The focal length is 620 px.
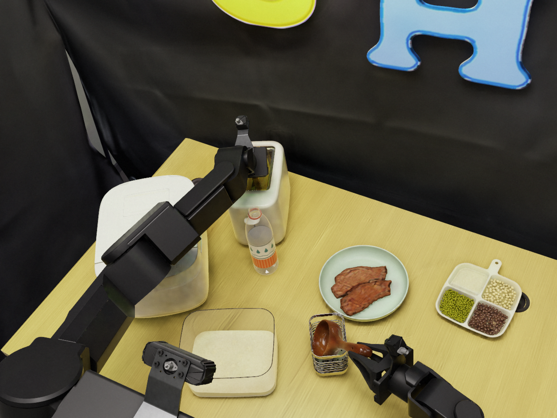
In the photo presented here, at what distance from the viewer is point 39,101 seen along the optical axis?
1.698 m

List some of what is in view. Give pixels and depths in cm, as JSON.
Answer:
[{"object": "red beans", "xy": [490, 318], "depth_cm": 136.7}, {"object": "white divided tray", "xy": [492, 270], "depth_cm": 143.6}, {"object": "light green plate", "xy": [382, 306], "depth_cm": 142.3}, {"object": "brown spoon", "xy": [328, 330], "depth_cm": 133.8}, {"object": "clear plastic box", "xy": [236, 387], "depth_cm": 127.4}, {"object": "clear plastic water bottle", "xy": [257, 220], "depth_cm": 138.4}]

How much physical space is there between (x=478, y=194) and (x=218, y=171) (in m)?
0.707

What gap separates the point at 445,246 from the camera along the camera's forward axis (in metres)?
1.518

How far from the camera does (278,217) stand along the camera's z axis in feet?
4.953

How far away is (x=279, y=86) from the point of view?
161.4 cm

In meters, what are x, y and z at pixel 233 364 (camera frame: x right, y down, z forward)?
(-0.097, 0.338, 1.346)

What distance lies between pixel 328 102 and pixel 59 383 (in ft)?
3.306

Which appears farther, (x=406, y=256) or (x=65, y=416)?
(x=406, y=256)

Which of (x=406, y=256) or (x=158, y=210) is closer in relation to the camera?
(x=158, y=210)

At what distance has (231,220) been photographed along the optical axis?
5.025 feet

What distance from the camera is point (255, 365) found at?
134.4 centimetres

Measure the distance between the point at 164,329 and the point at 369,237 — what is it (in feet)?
1.816

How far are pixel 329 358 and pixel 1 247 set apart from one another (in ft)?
3.425

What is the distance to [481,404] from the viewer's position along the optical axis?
1.258m

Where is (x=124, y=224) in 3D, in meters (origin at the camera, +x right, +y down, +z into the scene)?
(-0.357, 0.035, 1.429)

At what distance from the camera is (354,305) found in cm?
142.0

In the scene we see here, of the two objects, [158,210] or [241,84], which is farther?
[241,84]
